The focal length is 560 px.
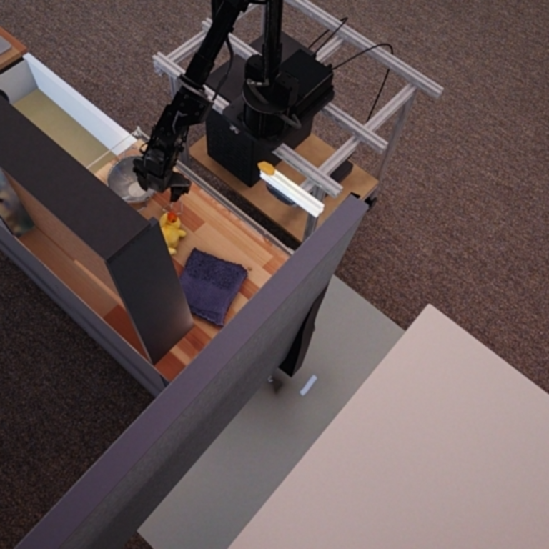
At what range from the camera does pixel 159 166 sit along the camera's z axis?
2.704 feet

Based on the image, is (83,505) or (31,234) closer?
(83,505)

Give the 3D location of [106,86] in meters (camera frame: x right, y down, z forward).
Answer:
(-0.540, -0.602, 1.800)

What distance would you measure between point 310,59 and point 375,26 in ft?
3.49

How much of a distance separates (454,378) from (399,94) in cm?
71.8

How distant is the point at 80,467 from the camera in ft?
4.25

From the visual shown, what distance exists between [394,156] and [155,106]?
2.522 feet

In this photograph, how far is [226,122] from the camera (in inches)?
51.41

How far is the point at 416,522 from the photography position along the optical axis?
1.977 feet

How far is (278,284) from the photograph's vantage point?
67.6 centimetres

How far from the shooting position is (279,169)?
4.896 ft

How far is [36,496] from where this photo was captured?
4.145ft

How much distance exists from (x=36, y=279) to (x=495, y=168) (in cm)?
137.6

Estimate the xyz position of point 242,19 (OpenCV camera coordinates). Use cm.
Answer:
(-11.2, -89.7, 197.5)

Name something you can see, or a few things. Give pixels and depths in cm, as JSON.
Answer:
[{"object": "yellow plush toy", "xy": [172, 227], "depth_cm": 95.4}, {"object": "purple cloth", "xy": [211, 272], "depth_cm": 94.0}]

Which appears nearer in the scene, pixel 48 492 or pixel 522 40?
pixel 48 492

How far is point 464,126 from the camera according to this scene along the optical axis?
5.989 feet
